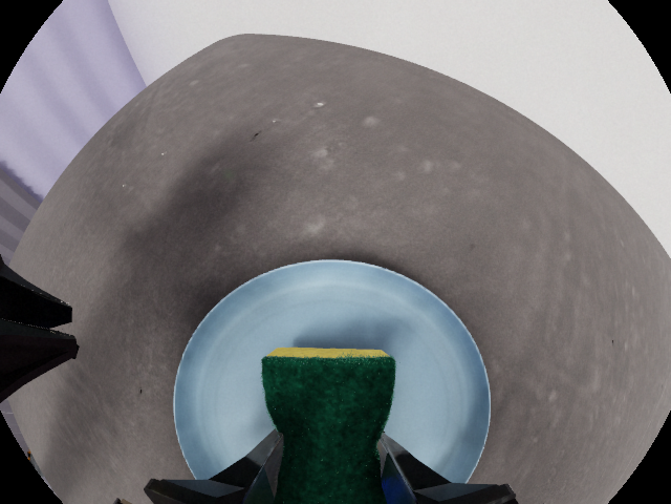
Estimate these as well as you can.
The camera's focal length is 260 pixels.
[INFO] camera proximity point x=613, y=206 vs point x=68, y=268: point x=68, y=268
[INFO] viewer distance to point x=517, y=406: 0.14 m
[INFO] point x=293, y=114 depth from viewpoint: 0.25 m
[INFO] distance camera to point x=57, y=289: 0.17 m
